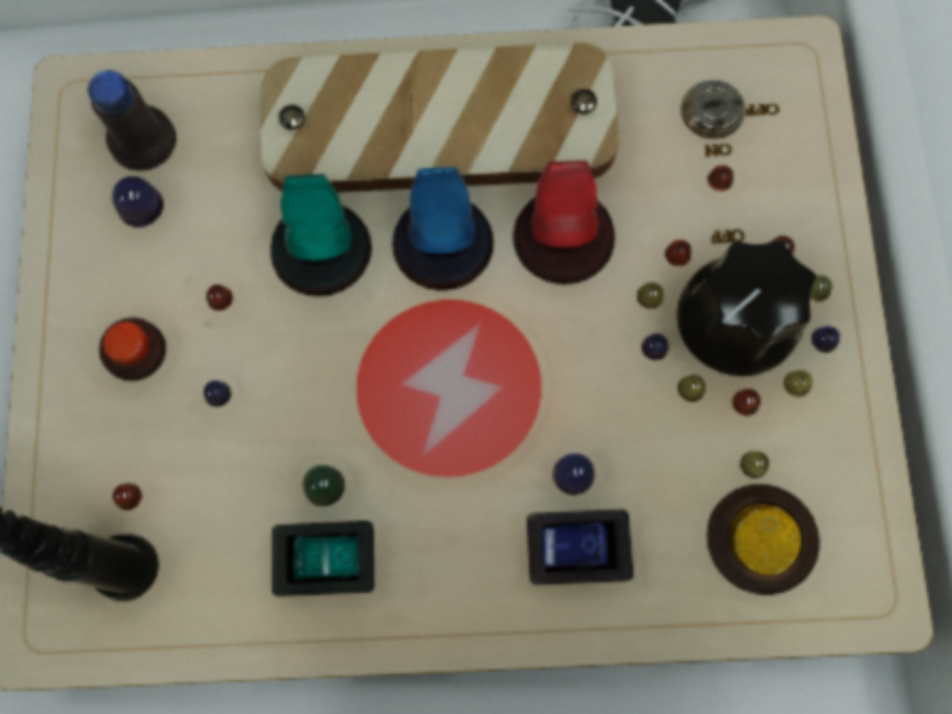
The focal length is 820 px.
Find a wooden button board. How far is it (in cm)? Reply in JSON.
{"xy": [383, 279], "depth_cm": 18.4}
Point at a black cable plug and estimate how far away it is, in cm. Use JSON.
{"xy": [126, 562], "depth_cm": 16.3}
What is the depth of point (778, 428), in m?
0.175
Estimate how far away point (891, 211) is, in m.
0.190
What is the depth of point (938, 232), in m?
0.188
